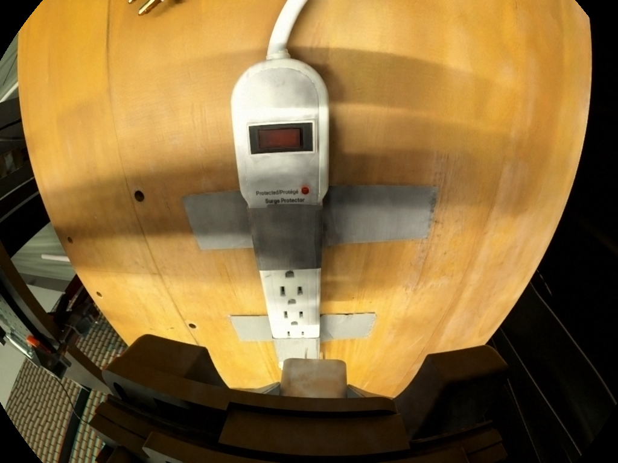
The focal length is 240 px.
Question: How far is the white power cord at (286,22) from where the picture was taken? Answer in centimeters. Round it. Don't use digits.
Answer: nine centimetres

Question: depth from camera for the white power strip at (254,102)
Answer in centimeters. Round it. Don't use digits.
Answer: ten centimetres

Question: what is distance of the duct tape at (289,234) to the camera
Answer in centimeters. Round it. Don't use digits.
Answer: fifteen centimetres

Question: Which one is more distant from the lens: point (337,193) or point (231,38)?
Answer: point (337,193)

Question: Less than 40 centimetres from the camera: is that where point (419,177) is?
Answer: yes

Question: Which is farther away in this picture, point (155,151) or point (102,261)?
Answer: point (102,261)

